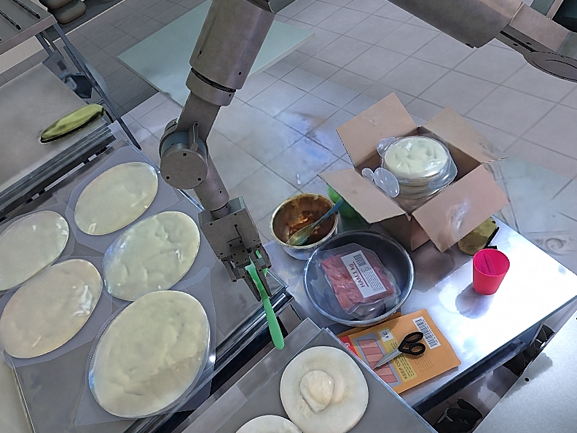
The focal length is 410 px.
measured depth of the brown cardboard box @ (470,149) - 42.3 in.
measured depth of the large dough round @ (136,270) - 41.9 in.
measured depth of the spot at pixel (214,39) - 18.3 in.
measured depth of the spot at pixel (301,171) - 88.0 in.
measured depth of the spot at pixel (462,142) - 43.1 in.
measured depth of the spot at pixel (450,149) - 43.6 in.
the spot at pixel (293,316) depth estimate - 67.1 in.
